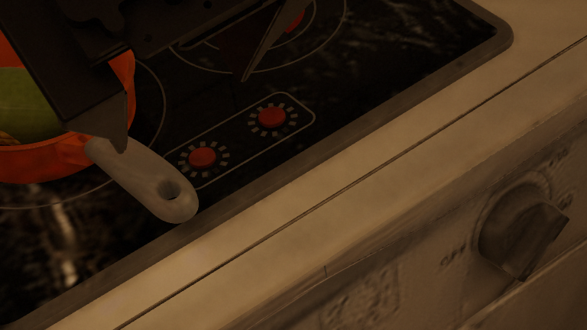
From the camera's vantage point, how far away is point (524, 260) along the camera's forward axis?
53.2cm

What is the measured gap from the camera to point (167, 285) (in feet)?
1.52

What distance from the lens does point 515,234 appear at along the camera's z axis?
0.53 m

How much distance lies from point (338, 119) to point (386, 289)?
0.08m

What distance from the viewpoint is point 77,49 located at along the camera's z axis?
0.33 meters

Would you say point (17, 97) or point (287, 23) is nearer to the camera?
point (287, 23)

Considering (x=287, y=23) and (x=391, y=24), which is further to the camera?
(x=391, y=24)

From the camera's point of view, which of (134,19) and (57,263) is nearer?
(134,19)

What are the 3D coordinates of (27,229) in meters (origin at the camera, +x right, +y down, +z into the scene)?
(-0.109, 0.027, 0.489)

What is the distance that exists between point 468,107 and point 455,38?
0.141 ft

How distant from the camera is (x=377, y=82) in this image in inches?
20.72

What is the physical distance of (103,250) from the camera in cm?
47.5

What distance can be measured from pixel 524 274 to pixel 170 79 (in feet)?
0.60

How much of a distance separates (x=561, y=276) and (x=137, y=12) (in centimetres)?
32.8

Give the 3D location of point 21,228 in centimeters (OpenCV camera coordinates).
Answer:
(-11.2, 2.6, 49.0)

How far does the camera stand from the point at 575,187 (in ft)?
1.85

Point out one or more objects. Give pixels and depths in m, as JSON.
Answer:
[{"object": "orange pan", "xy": [155, 181], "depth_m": 0.449}, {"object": "stove knob", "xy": [519, 241], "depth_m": 0.533}]

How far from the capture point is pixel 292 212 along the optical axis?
48.2 centimetres
